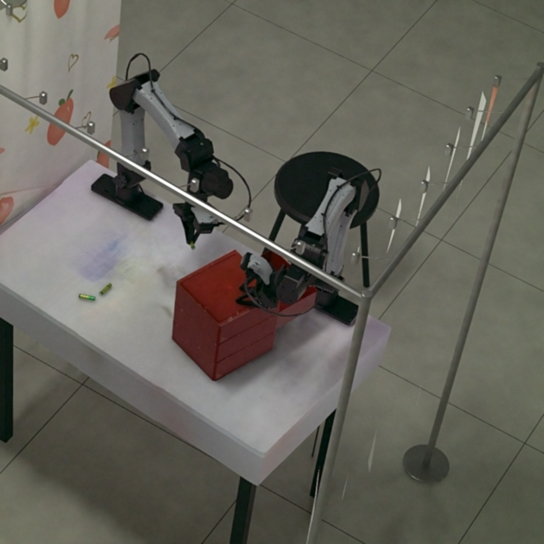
Operator: Which one is more distant from the lens: pixel [251, 252] or pixel [529, 368]? Format: JSON
Robot: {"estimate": "pixel [529, 368]"}
Operator: Which one is more distant from the lens: pixel [279, 518] or pixel [167, 82]? Format: JSON
Robot: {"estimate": "pixel [167, 82]"}
Operator: Which one is more distant from the lens: pixel [179, 246] or pixel [407, 300]? Format: JSON
Robot: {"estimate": "pixel [407, 300]"}
